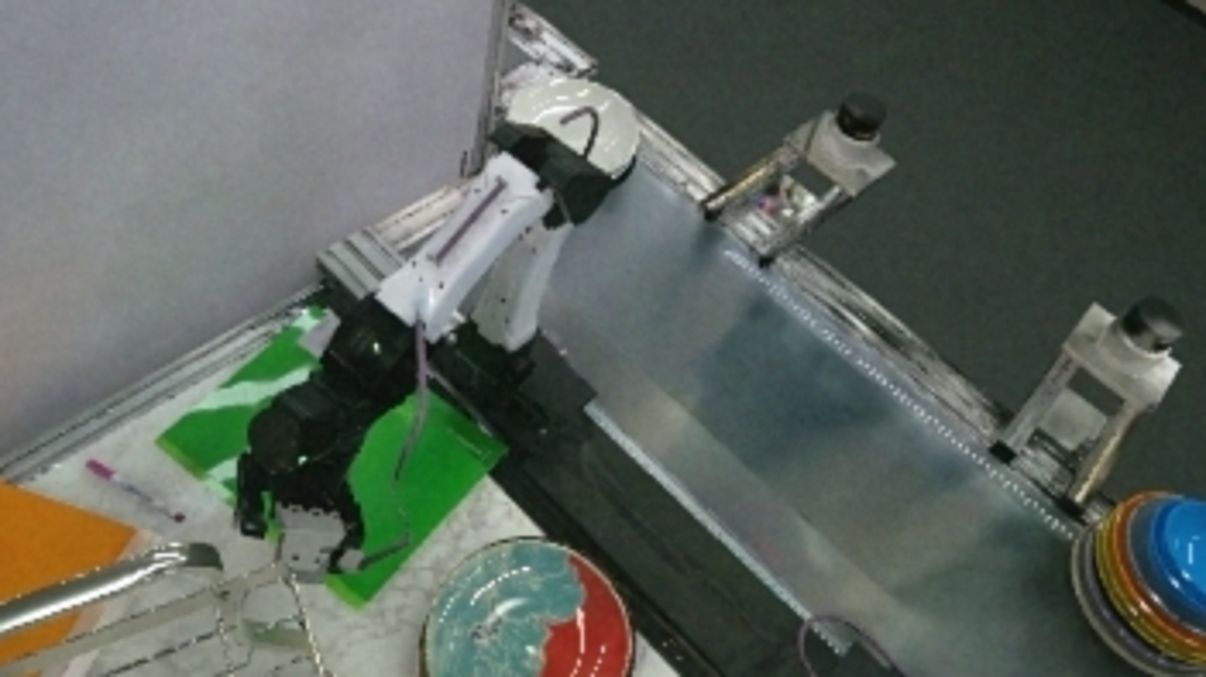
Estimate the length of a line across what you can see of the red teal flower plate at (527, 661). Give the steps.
Real size ~ 21.6 cm
Edges: (426, 646), (631, 646)
Size in the image = 631 - 426 = 205 px
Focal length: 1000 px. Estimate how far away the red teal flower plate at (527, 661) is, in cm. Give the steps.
Depth = focal length * real size / size in the image = 1000 * 21.6 / 205 = 105.4 cm
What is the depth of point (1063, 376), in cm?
146.7
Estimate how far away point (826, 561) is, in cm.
122.3
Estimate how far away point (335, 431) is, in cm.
87.4
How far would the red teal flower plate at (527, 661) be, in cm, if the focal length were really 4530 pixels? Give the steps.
Depth = focal length * real size / size in the image = 4530 * 21.6 / 205 = 477.3 cm
